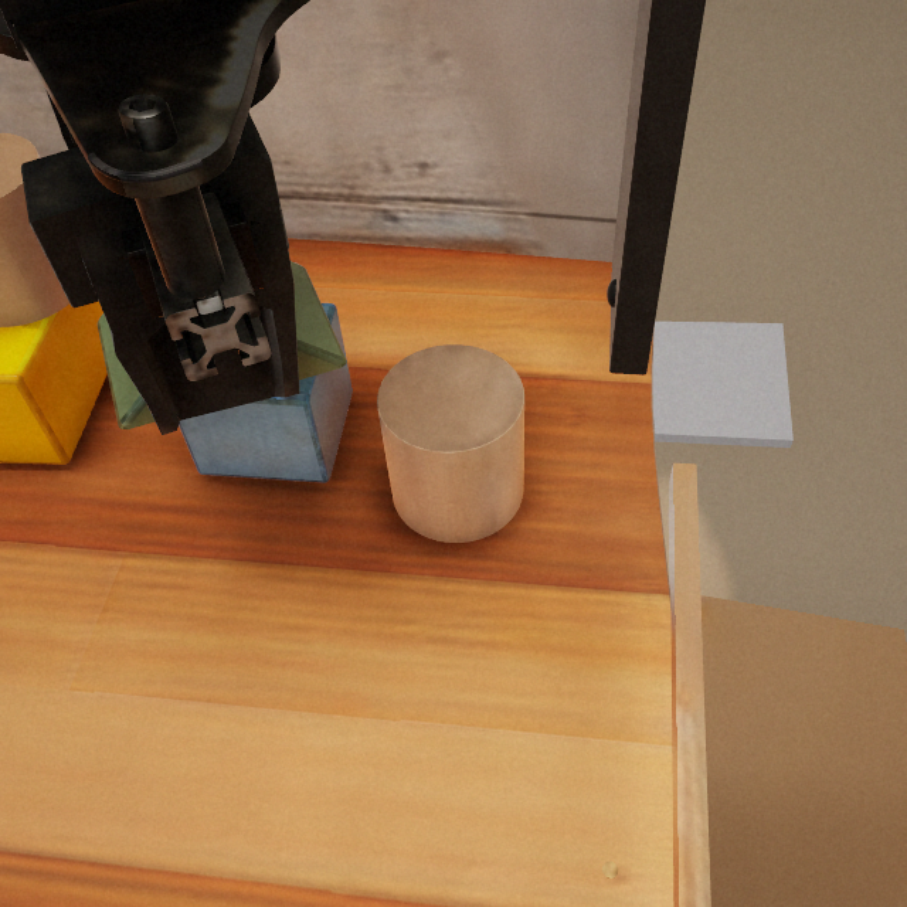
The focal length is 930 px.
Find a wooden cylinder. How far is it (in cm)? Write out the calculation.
Pixel: (479, 406)
Edge pixels: (450, 344), (450, 542)
Span in the image = 542 - 344 = 198 px
True span ≈ 4.1 cm
Distance = focal length · true span / span in the image = 930 · 4.1 / 198 = 19.3 cm
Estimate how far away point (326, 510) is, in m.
0.20
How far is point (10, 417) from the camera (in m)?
0.20
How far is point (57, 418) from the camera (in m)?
0.21
